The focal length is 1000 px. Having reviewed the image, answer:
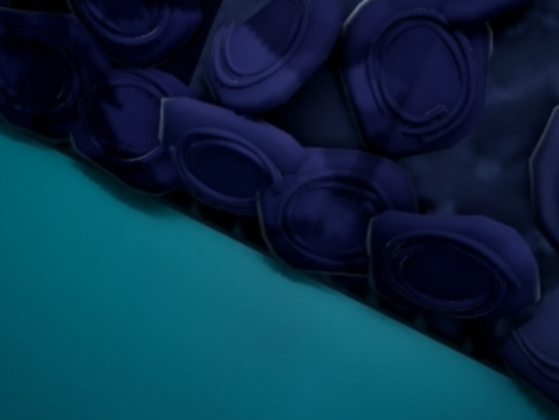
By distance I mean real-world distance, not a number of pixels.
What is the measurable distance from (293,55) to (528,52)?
143 millimetres

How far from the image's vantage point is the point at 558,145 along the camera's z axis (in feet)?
1.923

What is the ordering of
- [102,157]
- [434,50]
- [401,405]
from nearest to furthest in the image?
[434,50] < [401,405] < [102,157]

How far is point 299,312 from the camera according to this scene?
67.4 cm

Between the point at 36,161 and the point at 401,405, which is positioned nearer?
the point at 401,405

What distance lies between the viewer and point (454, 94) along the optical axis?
60.7cm

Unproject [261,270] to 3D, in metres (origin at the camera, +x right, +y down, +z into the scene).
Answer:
(-0.013, 0.041, 0.686)

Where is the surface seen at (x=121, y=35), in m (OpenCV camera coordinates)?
(-0.106, -0.118, 0.668)

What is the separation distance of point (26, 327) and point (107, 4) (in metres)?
0.228

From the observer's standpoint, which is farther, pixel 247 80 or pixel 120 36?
pixel 120 36

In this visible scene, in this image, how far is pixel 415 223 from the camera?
61.0 cm

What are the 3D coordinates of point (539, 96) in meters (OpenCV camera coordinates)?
(0.156, -0.068, 0.597)

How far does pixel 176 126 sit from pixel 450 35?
7.33 inches

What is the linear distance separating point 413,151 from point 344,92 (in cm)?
5.8

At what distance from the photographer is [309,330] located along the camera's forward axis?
0.670 meters

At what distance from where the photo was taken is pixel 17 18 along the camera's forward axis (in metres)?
0.688

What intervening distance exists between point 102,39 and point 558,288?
1.118 feet

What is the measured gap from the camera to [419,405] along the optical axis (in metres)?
0.648

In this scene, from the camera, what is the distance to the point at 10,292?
698 millimetres

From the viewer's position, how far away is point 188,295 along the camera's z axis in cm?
68.5

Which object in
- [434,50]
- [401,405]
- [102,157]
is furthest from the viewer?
[102,157]

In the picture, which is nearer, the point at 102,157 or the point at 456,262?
the point at 456,262

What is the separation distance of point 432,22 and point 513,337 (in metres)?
0.205
